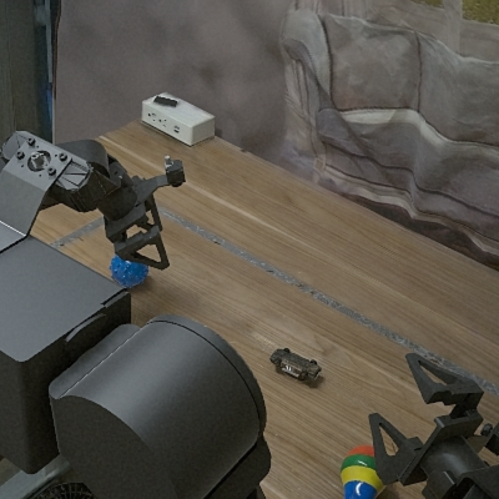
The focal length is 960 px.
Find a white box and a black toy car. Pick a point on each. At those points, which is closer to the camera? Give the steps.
White box: pixel (191, 130), depth ≈ 186.0 cm
Black toy car: pixel (308, 368), depth ≈ 135.4 cm
Depths: 135.4 < 186.0
Answer: black toy car
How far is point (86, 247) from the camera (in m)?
1.604
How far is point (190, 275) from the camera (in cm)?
155.5
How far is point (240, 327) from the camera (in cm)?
145.6
